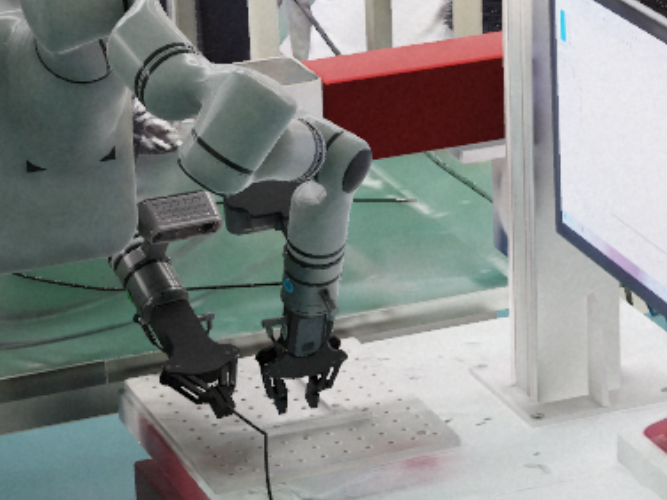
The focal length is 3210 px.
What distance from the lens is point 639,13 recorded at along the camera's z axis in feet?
9.91

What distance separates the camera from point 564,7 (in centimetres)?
321.7

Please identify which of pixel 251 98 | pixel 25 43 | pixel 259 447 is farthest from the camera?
pixel 259 447

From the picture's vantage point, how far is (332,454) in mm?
3316

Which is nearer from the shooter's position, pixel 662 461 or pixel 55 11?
pixel 55 11

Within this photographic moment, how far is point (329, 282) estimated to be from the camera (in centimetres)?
310.7

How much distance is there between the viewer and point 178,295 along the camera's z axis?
3416 millimetres

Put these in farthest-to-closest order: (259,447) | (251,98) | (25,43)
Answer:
(259,447) > (25,43) > (251,98)

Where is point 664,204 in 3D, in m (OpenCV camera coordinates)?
(0.314, -0.043, 3.035)

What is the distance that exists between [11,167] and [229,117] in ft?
1.41

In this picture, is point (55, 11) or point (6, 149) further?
point (6, 149)

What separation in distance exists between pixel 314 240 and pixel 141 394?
493 mm

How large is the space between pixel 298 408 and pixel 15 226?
1.378ft

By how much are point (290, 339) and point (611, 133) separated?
14.79 inches

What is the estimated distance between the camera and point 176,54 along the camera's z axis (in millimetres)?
2875

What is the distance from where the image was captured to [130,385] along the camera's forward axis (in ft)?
11.52

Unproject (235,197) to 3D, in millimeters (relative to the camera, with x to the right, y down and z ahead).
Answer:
(-96, -51, 3148)

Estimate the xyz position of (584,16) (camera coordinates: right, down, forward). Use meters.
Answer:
(0.248, -0.231, 3.168)

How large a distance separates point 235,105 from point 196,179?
0.08 metres

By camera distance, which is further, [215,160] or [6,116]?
[6,116]

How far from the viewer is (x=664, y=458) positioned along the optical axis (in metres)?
3.21

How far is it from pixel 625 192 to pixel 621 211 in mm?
25

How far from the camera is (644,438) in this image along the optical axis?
3.26m
